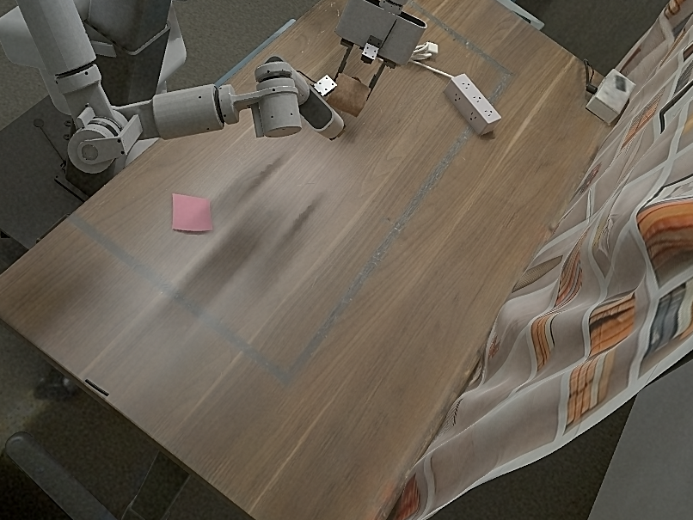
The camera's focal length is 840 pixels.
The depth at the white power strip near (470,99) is 1.90 m.
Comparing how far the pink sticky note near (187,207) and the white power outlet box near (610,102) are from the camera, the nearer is the pink sticky note.
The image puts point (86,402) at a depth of 2.19 m.
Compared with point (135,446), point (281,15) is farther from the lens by 1.00 m.
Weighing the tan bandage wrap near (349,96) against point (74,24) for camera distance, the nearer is point (74,24).
